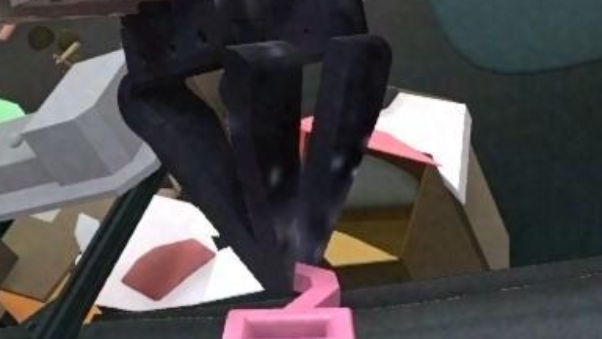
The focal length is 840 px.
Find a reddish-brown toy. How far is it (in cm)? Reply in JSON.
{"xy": [155, 269], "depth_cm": 103.6}
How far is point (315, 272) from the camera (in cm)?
23.6
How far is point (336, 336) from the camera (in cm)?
18.9
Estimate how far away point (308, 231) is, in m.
0.243
